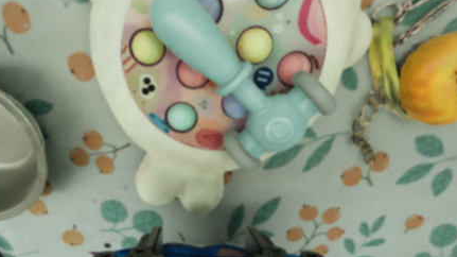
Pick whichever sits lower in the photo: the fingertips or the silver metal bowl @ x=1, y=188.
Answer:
The fingertips
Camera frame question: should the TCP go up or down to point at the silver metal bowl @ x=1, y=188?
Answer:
up
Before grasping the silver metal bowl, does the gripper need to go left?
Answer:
Yes
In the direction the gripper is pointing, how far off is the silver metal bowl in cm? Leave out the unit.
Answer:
5.9
